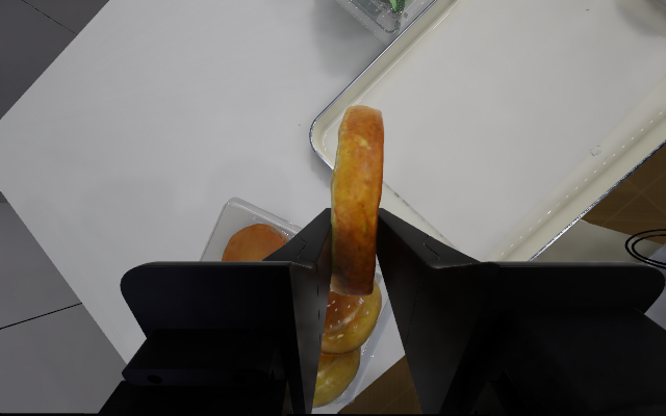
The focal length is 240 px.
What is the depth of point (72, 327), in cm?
58.5
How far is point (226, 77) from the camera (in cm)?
30.3
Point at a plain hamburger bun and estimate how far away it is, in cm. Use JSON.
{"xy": [352, 215], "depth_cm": 8.4}
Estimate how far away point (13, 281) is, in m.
0.561
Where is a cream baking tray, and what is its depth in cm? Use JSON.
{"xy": [633, 138], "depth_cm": 24.5}
